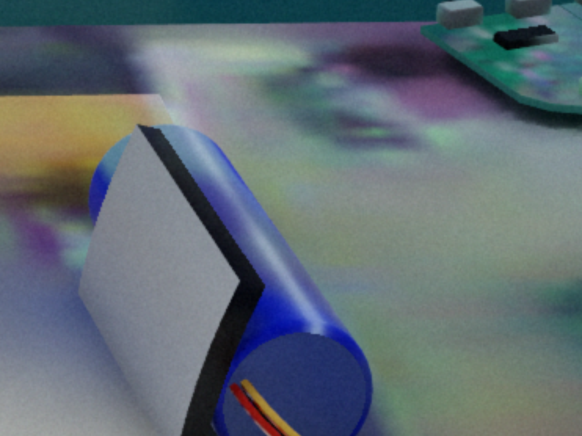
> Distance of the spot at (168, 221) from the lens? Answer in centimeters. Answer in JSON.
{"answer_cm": 50.3}
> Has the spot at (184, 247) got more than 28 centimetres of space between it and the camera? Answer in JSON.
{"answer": true}
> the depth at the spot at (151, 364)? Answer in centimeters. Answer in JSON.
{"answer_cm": 49.7}
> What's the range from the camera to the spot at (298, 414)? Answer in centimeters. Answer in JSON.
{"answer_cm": 48.6}
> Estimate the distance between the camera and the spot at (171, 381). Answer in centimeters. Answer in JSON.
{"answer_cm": 48.9}
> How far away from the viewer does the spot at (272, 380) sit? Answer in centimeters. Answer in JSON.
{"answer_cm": 48.3}
